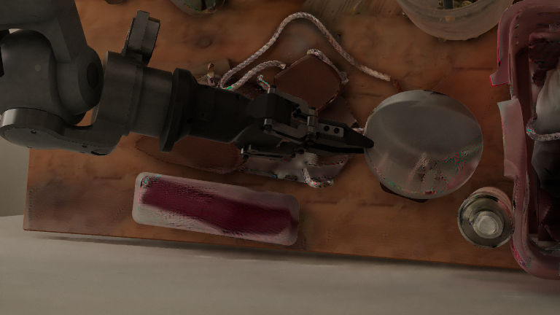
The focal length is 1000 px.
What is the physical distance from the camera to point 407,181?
3.082ft

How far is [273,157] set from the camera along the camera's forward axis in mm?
956

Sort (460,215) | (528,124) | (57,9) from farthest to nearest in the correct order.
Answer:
(528,124) → (460,215) → (57,9)

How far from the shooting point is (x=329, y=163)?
1078 millimetres

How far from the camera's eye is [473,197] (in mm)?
888

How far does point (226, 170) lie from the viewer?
43.00 inches

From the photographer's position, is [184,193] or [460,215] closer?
[460,215]

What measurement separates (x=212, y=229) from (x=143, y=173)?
0.10 m

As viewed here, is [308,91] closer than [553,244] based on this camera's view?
No

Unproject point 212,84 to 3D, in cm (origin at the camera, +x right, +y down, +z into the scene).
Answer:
(-7.3, -7.9, 107.7)

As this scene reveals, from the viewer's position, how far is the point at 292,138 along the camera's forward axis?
0.91 meters

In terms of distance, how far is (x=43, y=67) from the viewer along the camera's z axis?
83.9 centimetres

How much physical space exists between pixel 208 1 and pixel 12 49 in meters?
0.29

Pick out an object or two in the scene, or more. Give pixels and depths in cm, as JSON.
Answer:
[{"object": "white twisted rope", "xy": [292, 17], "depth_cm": 107.9}, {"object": "grey round lid", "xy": [419, 123], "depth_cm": 96.1}, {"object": "spray can", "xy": [476, 219], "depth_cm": 87.3}]

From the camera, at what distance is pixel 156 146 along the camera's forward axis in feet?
3.63

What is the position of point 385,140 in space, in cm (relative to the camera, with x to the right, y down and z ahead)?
(10.1, -1.6, 95.4)

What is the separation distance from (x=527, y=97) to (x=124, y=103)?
0.42m

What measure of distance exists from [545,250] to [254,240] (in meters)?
0.30
